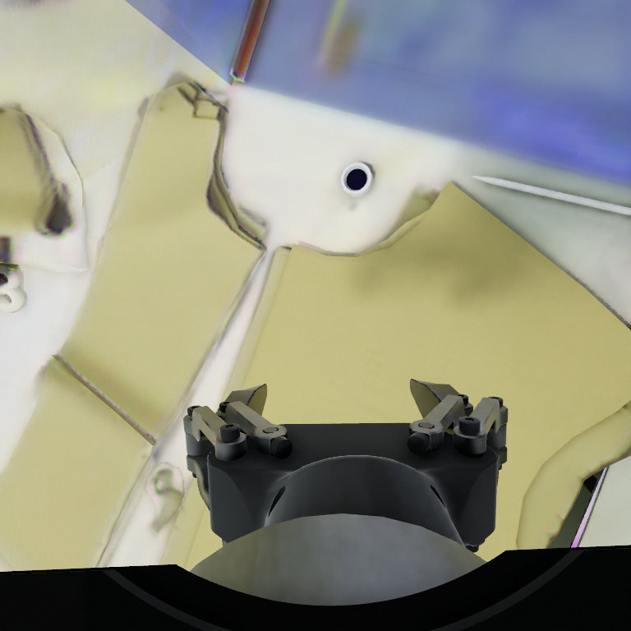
I want to know how far the long white pen located at (565, 197) is from the camera. I need it in inches.
12.7
I want to know how far the short white cylinder located at (352, 180) is from the camera. I need it in inches.
14.9
I want to know how far pixel (246, 55) is from the camera. I need it in inches.
16.3
